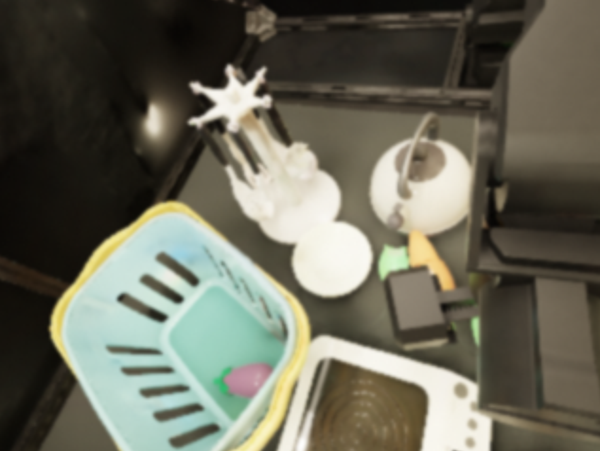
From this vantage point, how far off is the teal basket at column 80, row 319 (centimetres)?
41.4

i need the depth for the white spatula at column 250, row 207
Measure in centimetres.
49.3

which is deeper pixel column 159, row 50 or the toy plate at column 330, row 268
pixel column 159, row 50

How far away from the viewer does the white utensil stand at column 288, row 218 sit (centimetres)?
52.0

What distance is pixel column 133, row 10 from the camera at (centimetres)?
50.2

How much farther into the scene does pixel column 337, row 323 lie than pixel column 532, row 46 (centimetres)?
30.4

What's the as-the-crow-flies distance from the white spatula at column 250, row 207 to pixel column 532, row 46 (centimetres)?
38.6

